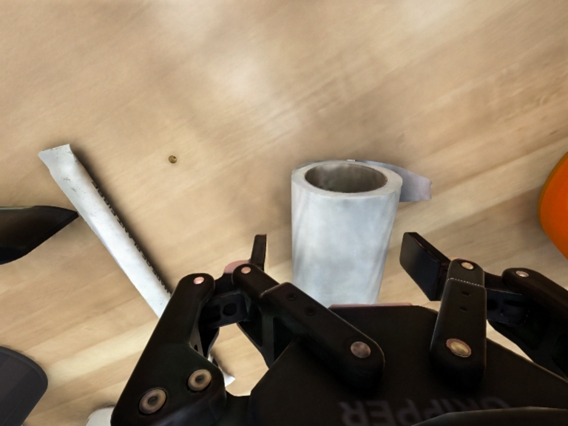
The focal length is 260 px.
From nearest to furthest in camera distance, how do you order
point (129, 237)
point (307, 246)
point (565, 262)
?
1. point (307, 246)
2. point (129, 237)
3. point (565, 262)

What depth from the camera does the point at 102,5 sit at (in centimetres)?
11.9

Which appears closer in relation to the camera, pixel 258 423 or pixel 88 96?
pixel 258 423

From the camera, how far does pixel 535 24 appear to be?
0.406ft

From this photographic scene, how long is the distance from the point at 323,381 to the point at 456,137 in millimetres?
149

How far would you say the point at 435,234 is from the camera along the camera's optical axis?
18.1cm

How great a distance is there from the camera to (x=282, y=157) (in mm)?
154

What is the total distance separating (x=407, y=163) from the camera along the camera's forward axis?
0.513 feet

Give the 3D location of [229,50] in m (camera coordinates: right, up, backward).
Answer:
(-0.027, 0.080, -0.128)

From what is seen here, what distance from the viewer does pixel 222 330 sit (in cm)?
22.7

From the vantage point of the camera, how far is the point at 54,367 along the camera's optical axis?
250 mm

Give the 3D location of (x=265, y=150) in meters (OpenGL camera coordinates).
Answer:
(-0.011, 0.036, -0.151)

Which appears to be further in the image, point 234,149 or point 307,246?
point 234,149

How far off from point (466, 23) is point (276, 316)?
0.515ft

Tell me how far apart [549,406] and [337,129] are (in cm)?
12.9

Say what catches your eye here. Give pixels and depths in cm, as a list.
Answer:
- white roll (360, 203): 10.8 cm
- long white stick (136, 270): 17.7 cm
- long black rod (23, 225): 14.6 cm

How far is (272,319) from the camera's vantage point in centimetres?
8.7

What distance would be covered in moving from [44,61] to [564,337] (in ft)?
0.81
